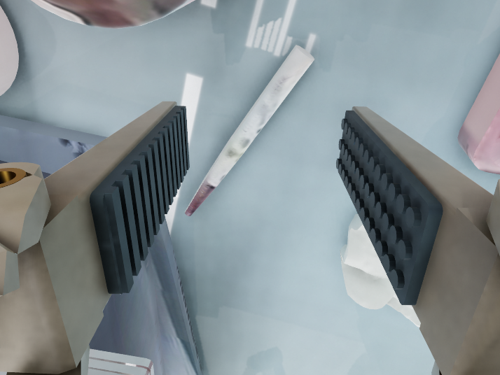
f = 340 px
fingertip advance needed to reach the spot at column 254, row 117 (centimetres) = 4.4
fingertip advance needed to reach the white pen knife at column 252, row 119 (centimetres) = 4.4
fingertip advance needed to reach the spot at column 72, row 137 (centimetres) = 5.4
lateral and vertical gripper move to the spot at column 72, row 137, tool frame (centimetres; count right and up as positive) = [-8.9, -1.9]
